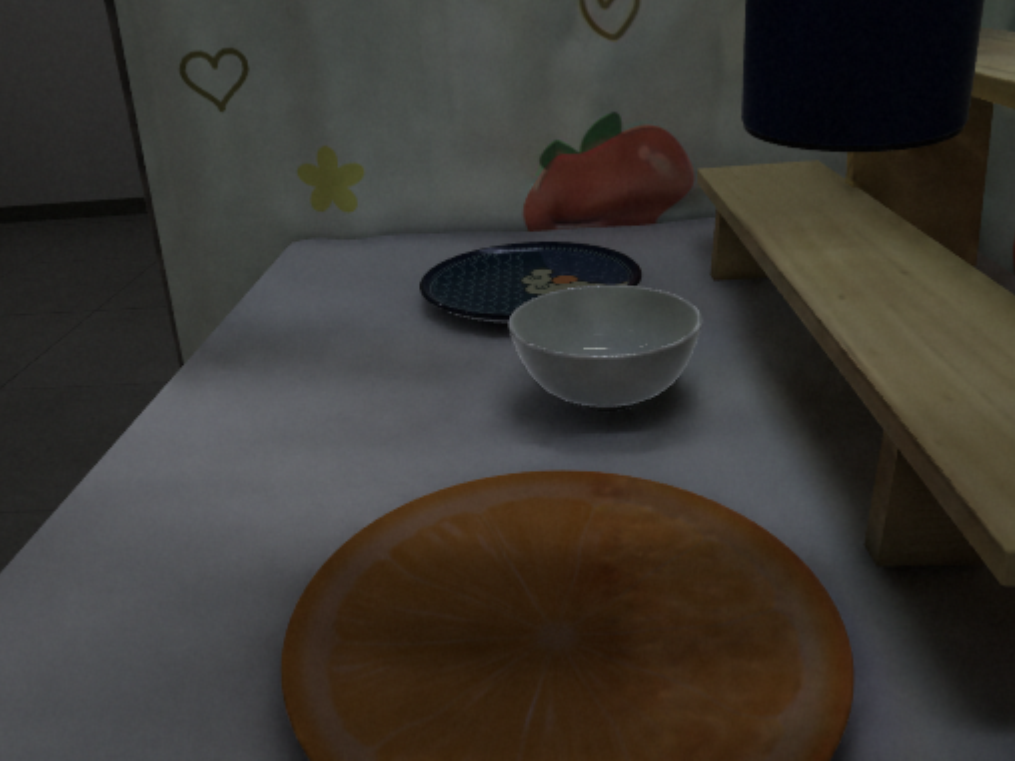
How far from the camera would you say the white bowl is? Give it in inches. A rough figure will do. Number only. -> 19
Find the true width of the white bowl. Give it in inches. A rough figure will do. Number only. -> 4
